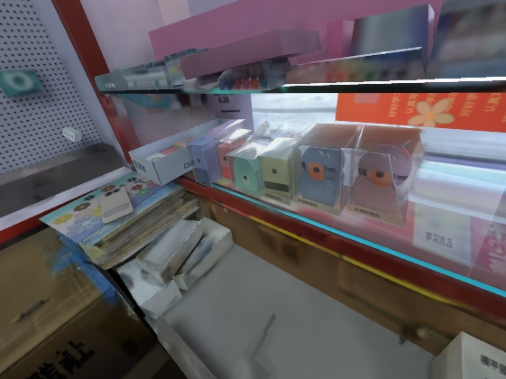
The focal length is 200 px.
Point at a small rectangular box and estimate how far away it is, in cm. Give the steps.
Pixel: (172, 241)
Endpoints: (158, 235), (187, 256)
Apparent size = √((187 - 158)² + (256 - 235)²) = 36 px
True size ≈ 10.1 cm
Depth = focal length · true size / apparent size = 200 · 10.1 / 36 = 56.1 cm
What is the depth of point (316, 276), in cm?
48.5
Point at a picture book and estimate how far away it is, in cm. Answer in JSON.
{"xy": [81, 220], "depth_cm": 50.7}
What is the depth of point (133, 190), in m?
0.608
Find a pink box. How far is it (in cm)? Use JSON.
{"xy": [279, 46], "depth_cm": 19.7}
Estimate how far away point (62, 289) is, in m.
0.440
